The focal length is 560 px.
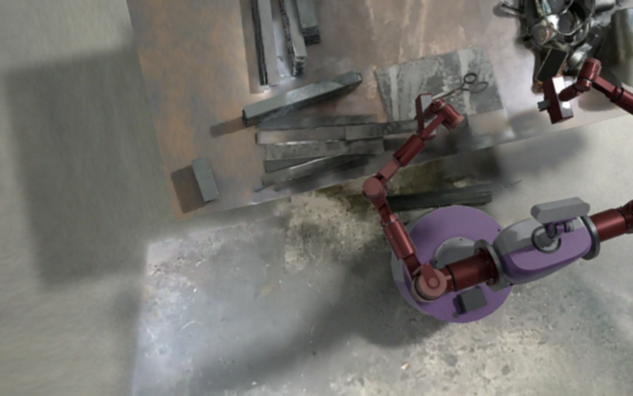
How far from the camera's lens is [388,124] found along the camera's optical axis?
2.207 meters

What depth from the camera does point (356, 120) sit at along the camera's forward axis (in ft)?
7.630

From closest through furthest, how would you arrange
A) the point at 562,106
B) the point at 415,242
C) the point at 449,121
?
the point at 449,121
the point at 562,106
the point at 415,242

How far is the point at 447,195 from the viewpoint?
9.676 feet

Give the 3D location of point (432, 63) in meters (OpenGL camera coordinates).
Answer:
(0.493, 0.574, -2.373)

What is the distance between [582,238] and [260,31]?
143.8 centimetres

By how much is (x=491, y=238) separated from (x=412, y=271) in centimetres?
97.5

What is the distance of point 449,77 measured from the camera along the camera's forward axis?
7.777 feet

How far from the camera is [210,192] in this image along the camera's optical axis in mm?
2178

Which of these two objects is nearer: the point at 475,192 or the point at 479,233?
the point at 479,233

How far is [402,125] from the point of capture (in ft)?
7.234

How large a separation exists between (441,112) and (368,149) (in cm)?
46.7

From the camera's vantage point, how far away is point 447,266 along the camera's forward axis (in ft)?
5.952

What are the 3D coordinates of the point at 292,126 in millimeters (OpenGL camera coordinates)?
(-101, 295, -2306)

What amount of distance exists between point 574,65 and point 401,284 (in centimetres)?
124.8

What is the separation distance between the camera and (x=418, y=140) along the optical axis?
1.870 metres

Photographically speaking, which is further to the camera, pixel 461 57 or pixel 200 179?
pixel 461 57
